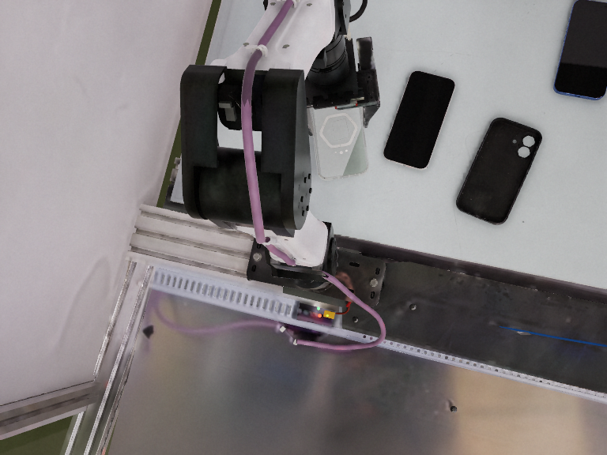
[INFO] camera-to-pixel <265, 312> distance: 33.0 in.
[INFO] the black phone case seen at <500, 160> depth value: 31.8 in.
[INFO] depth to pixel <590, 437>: 29.2 in.
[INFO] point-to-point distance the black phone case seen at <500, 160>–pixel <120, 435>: 28.1 in.
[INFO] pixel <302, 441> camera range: 31.7 in.
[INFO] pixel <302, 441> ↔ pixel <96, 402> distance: 13.1 in.
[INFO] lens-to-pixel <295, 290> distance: 32.9 in.
